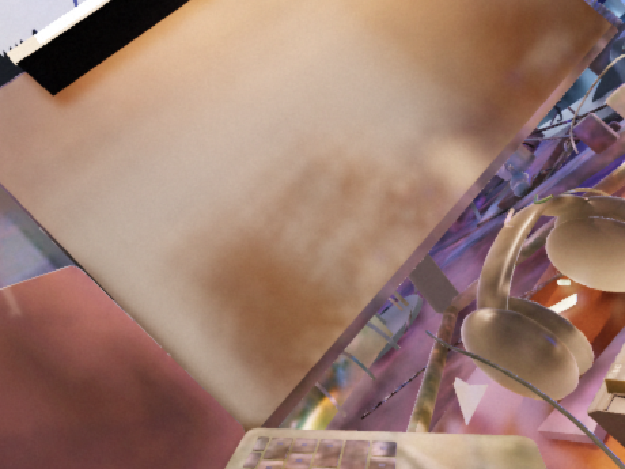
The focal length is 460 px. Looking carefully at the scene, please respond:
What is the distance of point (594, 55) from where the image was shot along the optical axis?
63.4 cm

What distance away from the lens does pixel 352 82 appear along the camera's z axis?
1.736 ft

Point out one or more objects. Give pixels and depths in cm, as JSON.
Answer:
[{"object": "headphones", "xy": [614, 260], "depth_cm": 38.5}]

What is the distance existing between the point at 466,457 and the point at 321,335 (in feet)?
0.53

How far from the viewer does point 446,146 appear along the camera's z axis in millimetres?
533

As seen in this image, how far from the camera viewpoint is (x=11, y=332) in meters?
0.29

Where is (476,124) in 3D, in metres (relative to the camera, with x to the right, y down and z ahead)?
(0.188, -0.127, 0.553)

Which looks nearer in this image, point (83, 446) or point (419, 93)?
point (83, 446)

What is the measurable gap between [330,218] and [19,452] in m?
0.33

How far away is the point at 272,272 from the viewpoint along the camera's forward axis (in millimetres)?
438

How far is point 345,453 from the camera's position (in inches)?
12.82

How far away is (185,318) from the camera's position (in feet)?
1.33

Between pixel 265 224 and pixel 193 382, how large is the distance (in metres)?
0.16

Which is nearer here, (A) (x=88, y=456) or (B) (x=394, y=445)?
(A) (x=88, y=456)

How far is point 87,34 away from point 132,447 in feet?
1.34

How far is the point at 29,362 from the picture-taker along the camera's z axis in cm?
28.0

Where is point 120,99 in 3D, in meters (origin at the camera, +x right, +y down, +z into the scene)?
(-0.197, -0.138, 0.453)

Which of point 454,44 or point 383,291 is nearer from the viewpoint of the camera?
point 383,291
